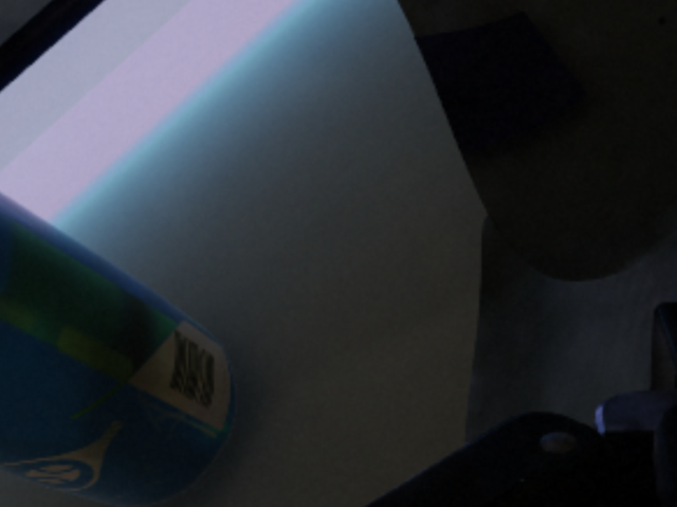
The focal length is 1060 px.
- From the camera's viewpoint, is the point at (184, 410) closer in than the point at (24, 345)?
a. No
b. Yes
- a
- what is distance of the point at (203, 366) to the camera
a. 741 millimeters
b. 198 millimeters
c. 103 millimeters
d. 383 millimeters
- d
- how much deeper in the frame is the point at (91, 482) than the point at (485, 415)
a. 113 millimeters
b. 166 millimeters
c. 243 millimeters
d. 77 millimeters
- a
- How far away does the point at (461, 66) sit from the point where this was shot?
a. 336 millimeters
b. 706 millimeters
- a
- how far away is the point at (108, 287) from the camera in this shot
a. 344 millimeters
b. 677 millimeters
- a
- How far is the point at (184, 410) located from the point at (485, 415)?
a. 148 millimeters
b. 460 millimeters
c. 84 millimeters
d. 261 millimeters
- a
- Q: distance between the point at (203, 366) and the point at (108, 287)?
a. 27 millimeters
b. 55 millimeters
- b
